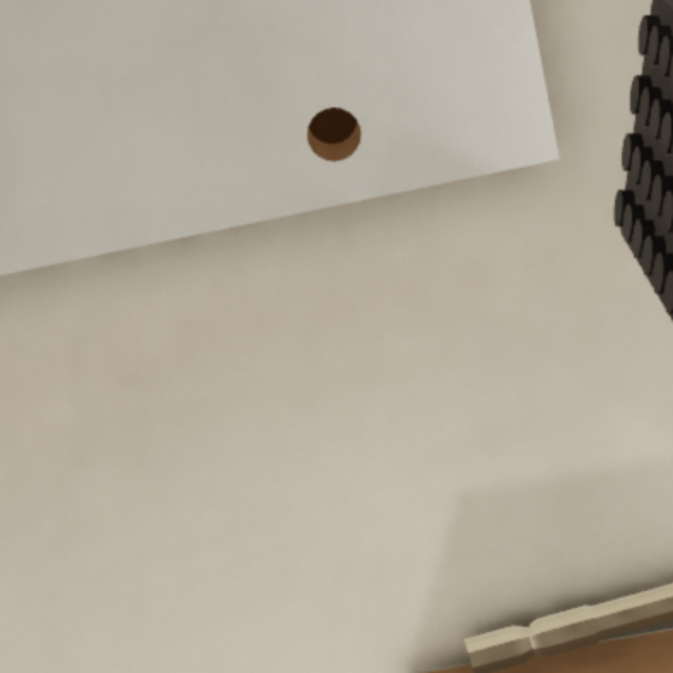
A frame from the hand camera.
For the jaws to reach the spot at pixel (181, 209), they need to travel 1 cm left, 3 cm down and 6 cm forward.
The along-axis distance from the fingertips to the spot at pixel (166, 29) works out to 6 cm.
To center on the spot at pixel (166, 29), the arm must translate left.
